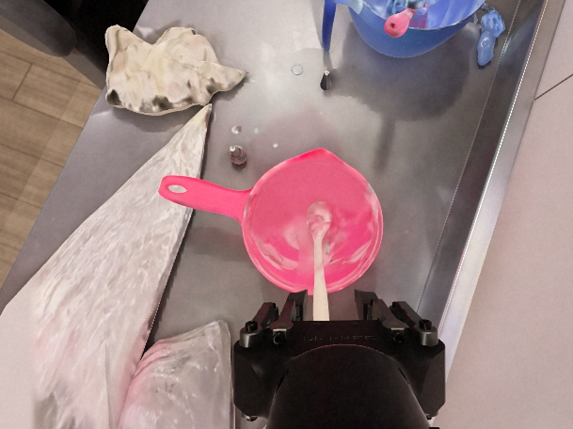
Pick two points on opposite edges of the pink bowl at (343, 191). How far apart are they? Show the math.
Physical size ≈ 15.5 cm
Opposite edges: (246, 247), (323, 148)
Apparent size = √((323 - 246)² + (247 - 148)²) = 125 px
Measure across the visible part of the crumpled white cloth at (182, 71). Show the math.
Physical size ≈ 20.4 cm
Opposite edges: (107, 68), (248, 74)
Apparent size = √((248 - 107)² + (74 - 68)²) = 141 px
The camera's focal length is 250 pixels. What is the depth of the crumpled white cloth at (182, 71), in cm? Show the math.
Depth = focal length · physical size / apparent size = 250 · 20.4 / 141 = 36.2 cm
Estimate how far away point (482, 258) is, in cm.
30.5
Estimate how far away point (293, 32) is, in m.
0.41
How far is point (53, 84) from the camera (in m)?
1.25
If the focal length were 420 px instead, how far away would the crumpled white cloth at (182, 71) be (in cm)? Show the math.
Depth = focal length · physical size / apparent size = 420 · 20.4 / 141 = 60.8 cm
